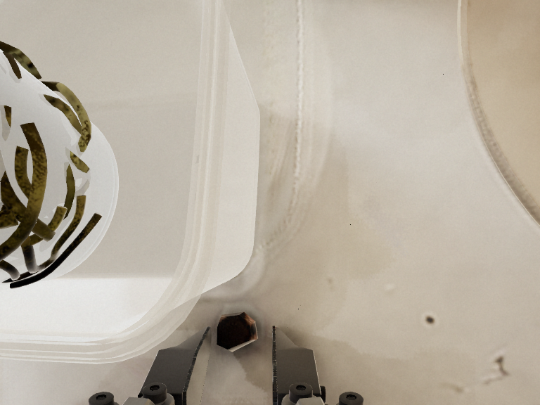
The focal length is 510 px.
From this vantage point, how far off is the potted orchid at (22, 238)? 170 millimetres
Distance of the potted orchid at (22, 238) relative to the point at (177, 399)? 76 millimetres
The point at (34, 207) and the dark brown chunk at (229, 332): how much farther off is the second one? 32 millimetres
Range to the point at (171, 396)? 137 millimetres
Tell me the distance from the viewpoint to the point at (190, 339). 178 millimetres
